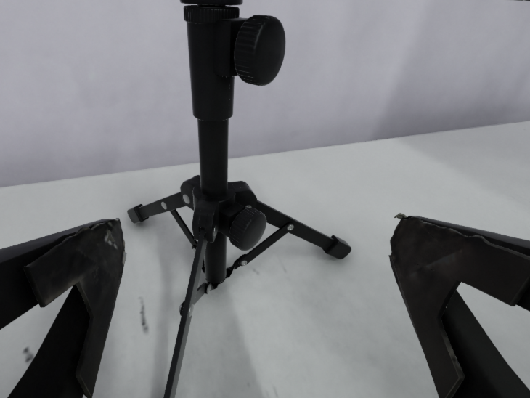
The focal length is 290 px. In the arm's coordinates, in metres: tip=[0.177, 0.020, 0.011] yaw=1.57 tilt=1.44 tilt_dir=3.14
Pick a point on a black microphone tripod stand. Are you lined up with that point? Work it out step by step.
Black microphone tripod stand: at (228, 46)
Where the gripper would land if it went straight down: (240, 396)
Offset right in the picture ≈ -0.009 m
Offset up in the picture ≈ 0.054 m
Picture right, in the arm's axes = (cos(yaw), sin(yaw)) = (cos(1.57), sin(1.57)) = (0.001, 1.000)
Picture up, in the arm's axes = (-sin(yaw), cos(yaw)) = (-1.000, 0.001)
Move = offset right × picture right + offset up × picture up = -0.009 × (0.001, 1.000) + 0.054 × (-1.000, 0.001) = (-0.054, -0.009) m
Goal = tip + move = (0.177, 0.020) + (-0.054, -0.009) = (0.123, 0.011) m
Length of the move = √((-0.054)² + (-0.009)²) = 0.055 m
Lined up (within 0.02 m)? 0.055 ≥ 0.02, so no
